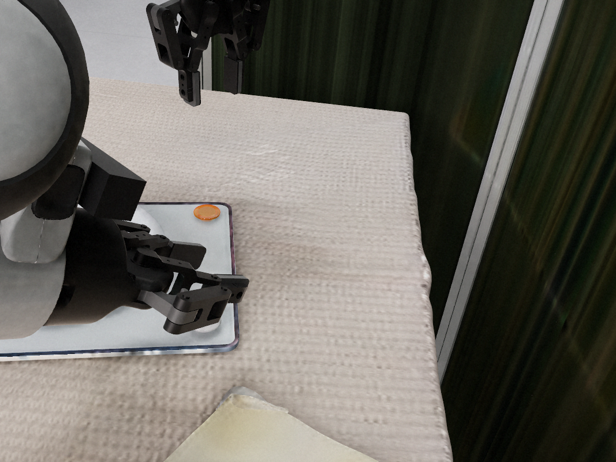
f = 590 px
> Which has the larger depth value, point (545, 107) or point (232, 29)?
Checking point (545, 107) against point (232, 29), the farther from the camera turns out to be point (545, 107).
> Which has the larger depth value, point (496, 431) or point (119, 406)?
Checking point (496, 431) against point (119, 406), the farther from the camera turns out to be point (496, 431).
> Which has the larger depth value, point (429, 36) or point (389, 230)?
Checking point (429, 36) against point (389, 230), the farther from the camera turns out to be point (429, 36).
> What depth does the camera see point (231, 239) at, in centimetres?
Along the camera's viewing axis, point (231, 239) is 62.9 centimeters out.
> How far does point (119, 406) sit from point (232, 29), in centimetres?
Straight-line distance, point (232, 29) to point (119, 406): 37.2 centimeters.
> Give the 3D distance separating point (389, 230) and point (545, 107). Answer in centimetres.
The Euclidean distance from point (389, 230) to point (545, 107) measures 32.9 centimeters.
